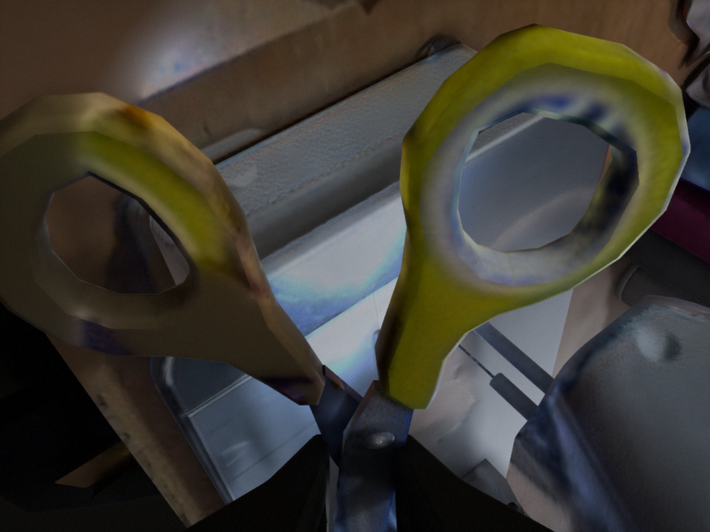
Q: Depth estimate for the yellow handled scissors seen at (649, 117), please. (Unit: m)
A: 0.070 metres
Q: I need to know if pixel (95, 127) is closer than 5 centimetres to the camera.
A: no
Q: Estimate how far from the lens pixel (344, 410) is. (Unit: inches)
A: 4.7 inches
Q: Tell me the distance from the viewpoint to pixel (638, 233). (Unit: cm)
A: 8.3 centimetres
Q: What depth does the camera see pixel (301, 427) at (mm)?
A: 238 millimetres
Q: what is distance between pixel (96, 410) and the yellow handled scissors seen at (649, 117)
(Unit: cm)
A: 82.9 centimetres
